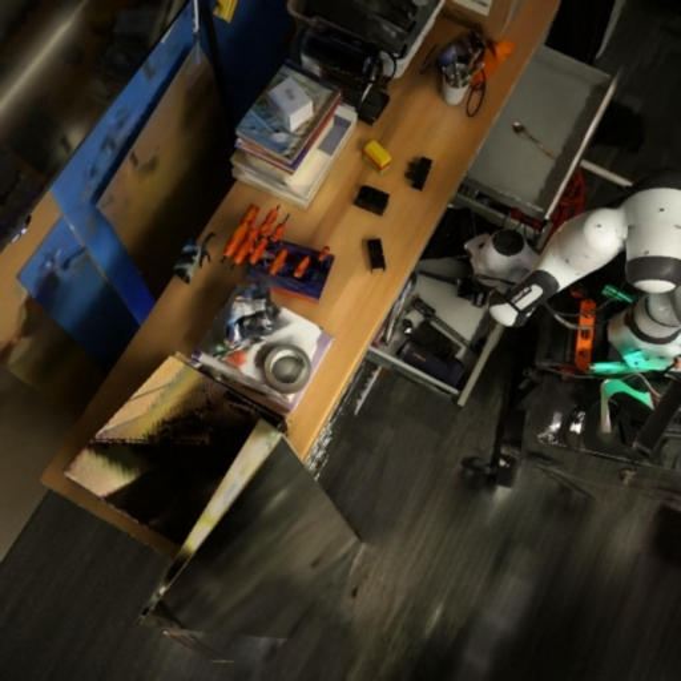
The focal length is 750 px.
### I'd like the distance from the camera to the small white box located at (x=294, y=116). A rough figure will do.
The camera is 1.7 metres from the small white box located at (x=294, y=116).

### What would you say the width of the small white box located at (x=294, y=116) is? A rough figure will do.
Something like 0.1 metres.

